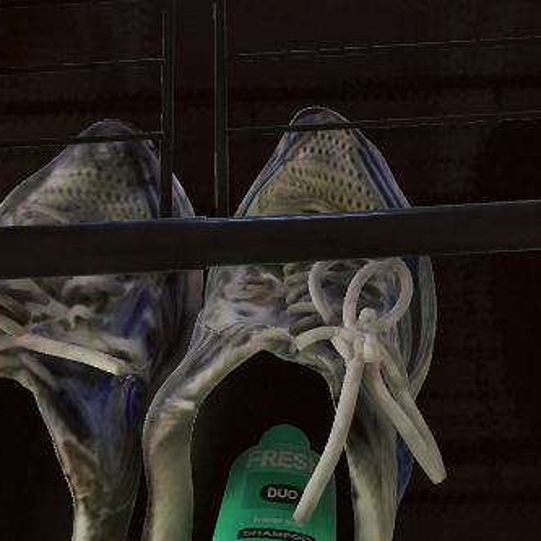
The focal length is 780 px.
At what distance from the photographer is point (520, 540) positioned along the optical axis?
0.328 m

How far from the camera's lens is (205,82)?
1.461ft

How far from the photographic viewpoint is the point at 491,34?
45.3cm

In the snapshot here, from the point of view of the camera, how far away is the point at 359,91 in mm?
438

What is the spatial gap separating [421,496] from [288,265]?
123 mm

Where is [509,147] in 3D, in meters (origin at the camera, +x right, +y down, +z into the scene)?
(0.125, -0.064, 0.418)

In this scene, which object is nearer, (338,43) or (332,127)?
(332,127)

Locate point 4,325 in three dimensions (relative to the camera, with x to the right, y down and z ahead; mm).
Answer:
(-91, 19, 265)

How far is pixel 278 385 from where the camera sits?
0.338 meters

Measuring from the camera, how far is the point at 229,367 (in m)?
0.252

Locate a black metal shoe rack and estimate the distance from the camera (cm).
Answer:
(426, 234), 22.9 cm

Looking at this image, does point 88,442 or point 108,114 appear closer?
point 88,442

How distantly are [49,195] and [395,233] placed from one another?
0.178 meters

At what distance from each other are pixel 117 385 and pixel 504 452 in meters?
0.177

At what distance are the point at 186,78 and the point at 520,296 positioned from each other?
0.711ft

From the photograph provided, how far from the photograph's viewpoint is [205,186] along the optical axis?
414mm

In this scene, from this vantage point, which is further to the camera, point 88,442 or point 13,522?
point 13,522

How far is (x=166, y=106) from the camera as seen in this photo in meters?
0.258
